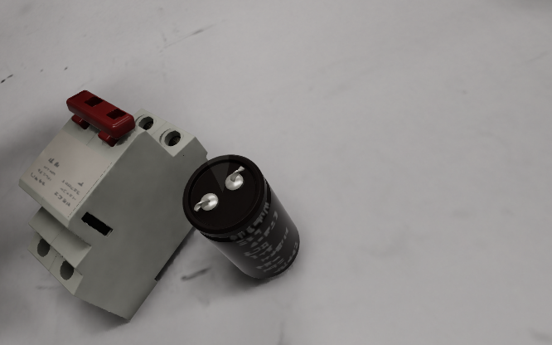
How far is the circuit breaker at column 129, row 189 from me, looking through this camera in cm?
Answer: 16 centimeters
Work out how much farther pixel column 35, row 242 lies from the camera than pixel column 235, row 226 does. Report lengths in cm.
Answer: 3 centimeters
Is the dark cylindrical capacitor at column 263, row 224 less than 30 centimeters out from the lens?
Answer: Yes
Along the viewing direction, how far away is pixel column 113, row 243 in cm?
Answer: 17 centimeters
